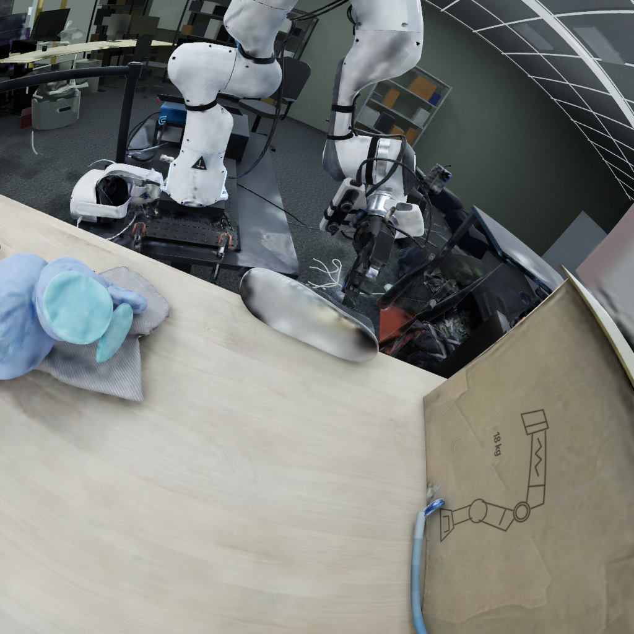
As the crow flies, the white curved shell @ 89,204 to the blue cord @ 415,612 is 93.4 cm.
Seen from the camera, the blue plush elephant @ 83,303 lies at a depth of 22.8 cm.
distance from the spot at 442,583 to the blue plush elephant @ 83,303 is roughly 51.4 cm
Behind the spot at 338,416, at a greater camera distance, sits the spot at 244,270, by 27.6 cm.
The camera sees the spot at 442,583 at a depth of 26.9 cm.
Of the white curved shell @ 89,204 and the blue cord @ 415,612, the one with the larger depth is the white curved shell.
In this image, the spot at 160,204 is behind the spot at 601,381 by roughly 45.4 cm.
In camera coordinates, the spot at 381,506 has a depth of 35.9 cm.
